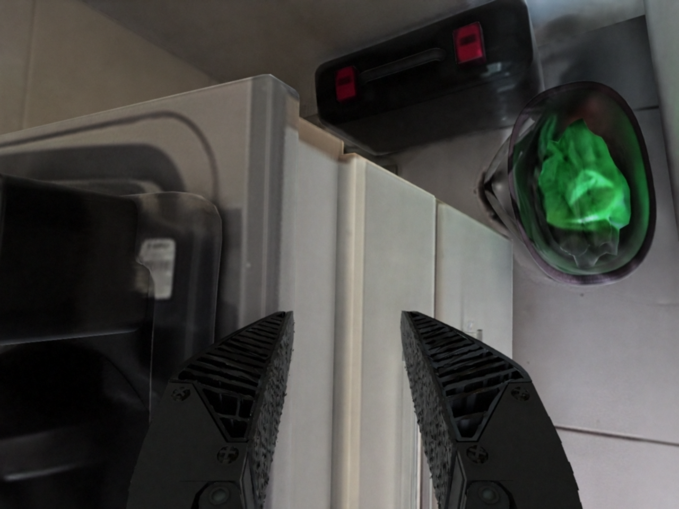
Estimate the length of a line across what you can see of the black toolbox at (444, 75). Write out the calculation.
Physical span ≈ 38.3 cm
Edges: (317, 106), (538, 53)
Span in the image = √((538 - 317)² + (106 - 53)²) = 227 px
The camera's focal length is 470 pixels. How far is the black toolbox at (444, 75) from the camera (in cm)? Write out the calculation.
Depth = focal length · physical span / span in the image = 470 · 38.3 / 227 = 79.3 cm
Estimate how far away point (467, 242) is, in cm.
52.7
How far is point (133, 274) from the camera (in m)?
0.21
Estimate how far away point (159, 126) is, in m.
0.23
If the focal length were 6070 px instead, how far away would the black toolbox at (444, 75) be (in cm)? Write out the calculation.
Depth = focal length · physical span / span in the image = 6070 · 38.3 / 227 = 1024.1 cm
